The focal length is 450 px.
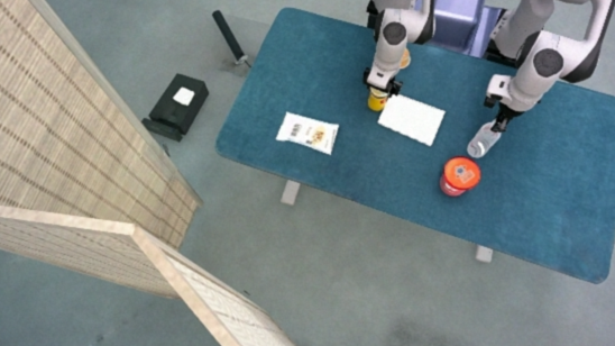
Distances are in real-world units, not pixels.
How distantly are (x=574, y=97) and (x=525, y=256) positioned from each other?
65.3cm

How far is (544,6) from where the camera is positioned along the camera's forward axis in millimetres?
1549

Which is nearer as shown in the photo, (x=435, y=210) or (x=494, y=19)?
(x=435, y=210)

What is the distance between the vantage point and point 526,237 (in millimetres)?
1534

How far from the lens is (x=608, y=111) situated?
169.2 centimetres

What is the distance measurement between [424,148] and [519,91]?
0.495 meters

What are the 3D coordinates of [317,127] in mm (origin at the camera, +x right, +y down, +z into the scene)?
(35, -168, 1678)

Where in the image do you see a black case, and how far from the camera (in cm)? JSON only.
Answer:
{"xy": [164, 116], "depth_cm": 242.8}

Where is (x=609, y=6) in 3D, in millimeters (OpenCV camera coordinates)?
(729, -402, 1114)

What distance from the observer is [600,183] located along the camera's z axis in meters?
1.596

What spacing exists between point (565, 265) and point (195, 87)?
6.301ft

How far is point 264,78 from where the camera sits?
1.775 m

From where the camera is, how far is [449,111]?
170.6 centimetres

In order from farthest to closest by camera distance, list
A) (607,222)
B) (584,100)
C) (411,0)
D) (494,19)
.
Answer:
(494,19) > (411,0) > (584,100) > (607,222)

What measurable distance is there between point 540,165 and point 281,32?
3.618 feet

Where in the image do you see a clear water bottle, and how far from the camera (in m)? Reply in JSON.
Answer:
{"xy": [486, 138], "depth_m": 1.463}

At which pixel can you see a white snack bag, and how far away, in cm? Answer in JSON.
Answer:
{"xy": [318, 136], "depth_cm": 166.6}

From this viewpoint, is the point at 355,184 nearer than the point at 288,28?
Yes

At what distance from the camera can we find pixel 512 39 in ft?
5.574

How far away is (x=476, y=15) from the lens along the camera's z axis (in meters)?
1.825

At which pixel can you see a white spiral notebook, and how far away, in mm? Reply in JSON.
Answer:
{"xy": [403, 108], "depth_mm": 1705}
